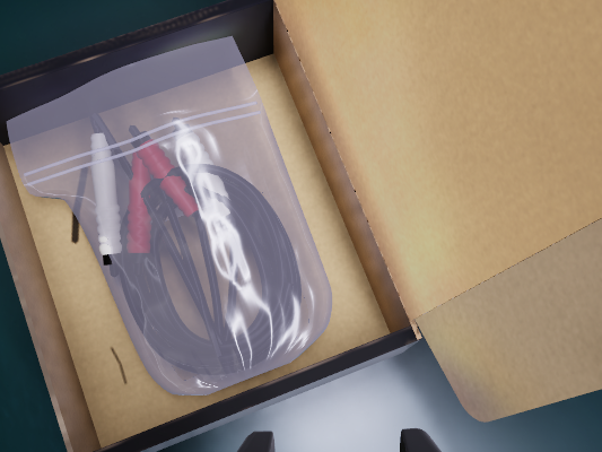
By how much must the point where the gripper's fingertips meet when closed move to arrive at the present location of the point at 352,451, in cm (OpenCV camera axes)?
(1.0, 3.2, 12.5)

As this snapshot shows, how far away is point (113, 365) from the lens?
0.24 meters

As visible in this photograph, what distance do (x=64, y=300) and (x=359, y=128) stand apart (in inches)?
4.00

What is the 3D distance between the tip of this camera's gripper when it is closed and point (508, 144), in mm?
82

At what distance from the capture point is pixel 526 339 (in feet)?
0.56

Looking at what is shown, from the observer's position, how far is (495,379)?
18.3 cm

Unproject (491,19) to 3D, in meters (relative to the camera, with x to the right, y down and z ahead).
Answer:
(0.038, -0.041, 0.162)

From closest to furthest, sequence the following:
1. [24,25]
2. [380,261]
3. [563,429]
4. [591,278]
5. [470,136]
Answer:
[591,278] < [470,136] < [380,261] < [563,429] < [24,25]

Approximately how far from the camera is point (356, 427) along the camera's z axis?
0.24 metres

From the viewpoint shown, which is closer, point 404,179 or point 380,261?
point 404,179

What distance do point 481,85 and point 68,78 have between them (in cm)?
12.0

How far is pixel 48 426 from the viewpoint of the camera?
236mm

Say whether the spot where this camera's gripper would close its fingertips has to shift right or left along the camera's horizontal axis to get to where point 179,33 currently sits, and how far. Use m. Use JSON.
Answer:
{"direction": "left", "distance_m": 0.039}

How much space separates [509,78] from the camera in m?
0.16

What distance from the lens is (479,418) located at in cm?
19.0

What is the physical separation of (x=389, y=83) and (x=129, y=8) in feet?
0.37

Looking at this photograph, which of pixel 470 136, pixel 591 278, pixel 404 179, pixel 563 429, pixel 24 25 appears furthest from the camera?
pixel 24 25

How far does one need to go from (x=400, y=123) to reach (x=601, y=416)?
0.11m

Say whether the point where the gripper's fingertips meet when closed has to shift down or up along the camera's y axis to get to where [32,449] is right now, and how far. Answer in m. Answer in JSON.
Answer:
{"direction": "down", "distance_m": 0.031}

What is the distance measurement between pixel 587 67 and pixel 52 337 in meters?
0.15

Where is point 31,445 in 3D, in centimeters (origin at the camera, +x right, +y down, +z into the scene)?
(-7.6, 6.2, 23.5)

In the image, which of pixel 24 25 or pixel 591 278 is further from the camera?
pixel 24 25

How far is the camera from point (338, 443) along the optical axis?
0.24 meters

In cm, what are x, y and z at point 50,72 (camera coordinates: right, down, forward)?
(-6.8, -4.1, 22.5)

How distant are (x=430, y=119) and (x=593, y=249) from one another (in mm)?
50

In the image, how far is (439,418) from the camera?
0.24 m
